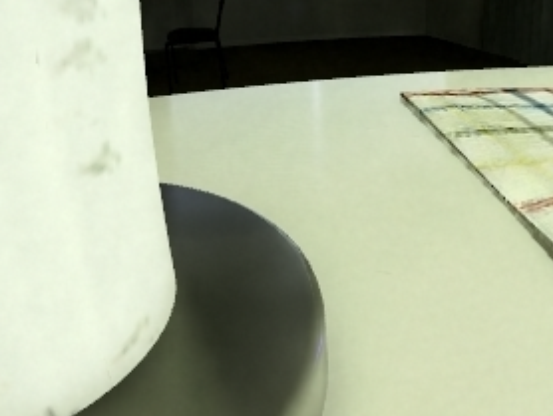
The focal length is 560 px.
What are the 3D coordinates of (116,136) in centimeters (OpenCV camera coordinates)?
(-2.9, -1.2, 9.7)

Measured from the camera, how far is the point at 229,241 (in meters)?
0.153

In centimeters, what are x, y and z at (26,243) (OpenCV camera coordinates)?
(-3.9, 0.6, 8.2)

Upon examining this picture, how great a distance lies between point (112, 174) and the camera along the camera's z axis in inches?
3.79

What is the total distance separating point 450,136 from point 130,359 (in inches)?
8.37

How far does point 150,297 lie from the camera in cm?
11.2

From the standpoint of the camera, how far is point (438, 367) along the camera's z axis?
12.3 centimetres

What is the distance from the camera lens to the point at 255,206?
21.5cm

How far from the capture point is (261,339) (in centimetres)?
11.3

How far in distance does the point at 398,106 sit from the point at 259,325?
25.2 centimetres

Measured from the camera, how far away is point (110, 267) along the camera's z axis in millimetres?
98

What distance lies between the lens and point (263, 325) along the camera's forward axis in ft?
0.384

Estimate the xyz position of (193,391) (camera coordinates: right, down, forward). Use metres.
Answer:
(-0.016, 0.034, 0.100)

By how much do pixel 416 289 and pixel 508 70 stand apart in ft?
1.171

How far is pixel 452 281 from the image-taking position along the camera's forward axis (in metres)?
0.156
